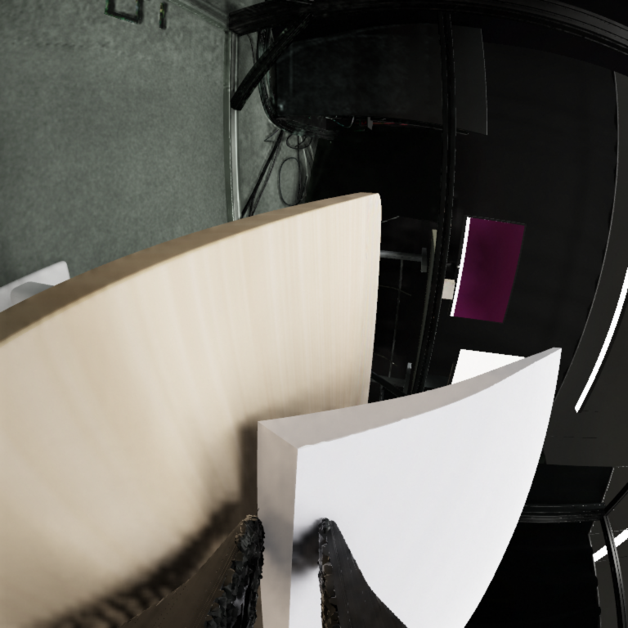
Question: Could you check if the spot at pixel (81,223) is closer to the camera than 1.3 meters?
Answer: yes

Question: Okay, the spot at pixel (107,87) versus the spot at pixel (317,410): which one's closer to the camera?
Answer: the spot at pixel (317,410)

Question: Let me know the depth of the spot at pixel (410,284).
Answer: 1.912 meters

